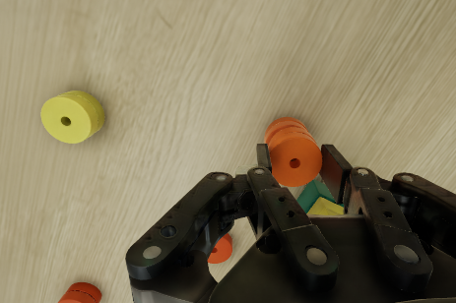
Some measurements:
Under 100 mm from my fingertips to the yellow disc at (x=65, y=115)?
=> Nope.
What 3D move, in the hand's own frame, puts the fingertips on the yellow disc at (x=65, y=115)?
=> Left by 161 mm; up by 22 mm; forward by 26 mm.
